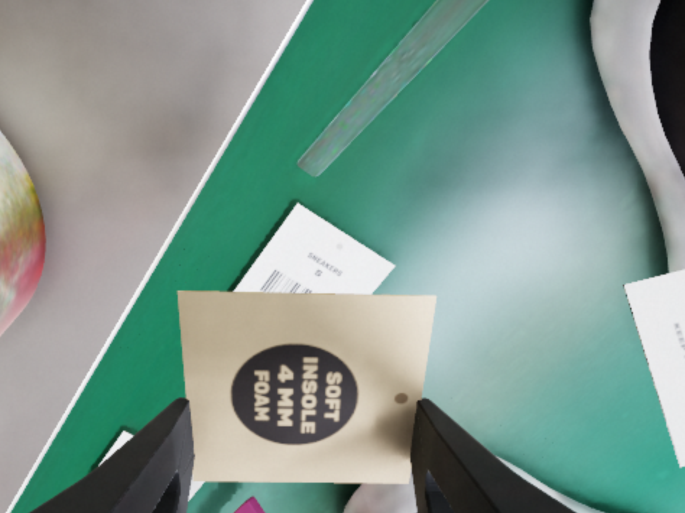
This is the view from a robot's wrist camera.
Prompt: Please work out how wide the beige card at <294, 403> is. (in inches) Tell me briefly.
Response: The physical width of the beige card at <294, 403> comes out to 1.9 in.

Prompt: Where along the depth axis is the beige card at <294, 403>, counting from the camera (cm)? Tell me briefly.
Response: From the viewpoint of this photo, the beige card at <294, 403> is 10.9 cm away.

